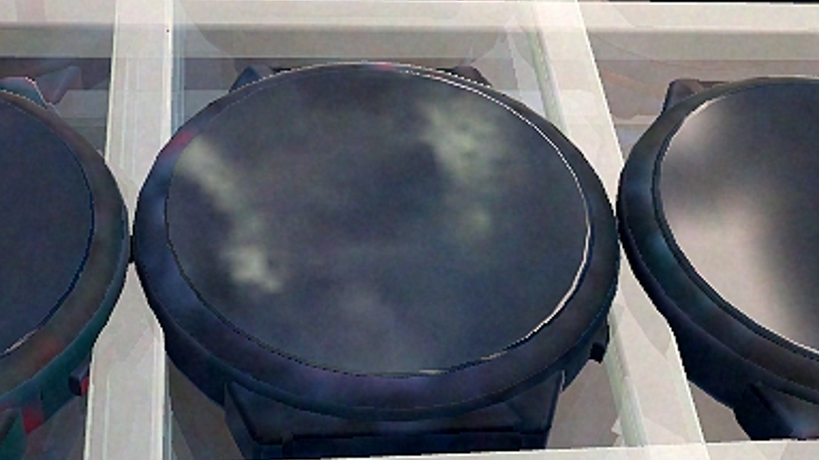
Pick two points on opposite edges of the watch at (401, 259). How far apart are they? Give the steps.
True size ≈ 5.2 cm
Endpoints: (135, 266), (619, 254)
Apparent size = √((619 − 135)² + (266 − 254)²) = 484 px
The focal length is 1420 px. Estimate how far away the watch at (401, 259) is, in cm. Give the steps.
Distance = focal length × true size / apparent size = 1420 × 5.2 / 484 = 15.3 cm
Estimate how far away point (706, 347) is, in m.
0.151
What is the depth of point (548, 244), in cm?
15.5
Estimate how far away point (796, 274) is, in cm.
15.6
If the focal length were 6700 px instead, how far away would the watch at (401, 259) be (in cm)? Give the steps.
Distance = focal length × true size / apparent size = 6700 × 5.2 / 484 = 72.0 cm
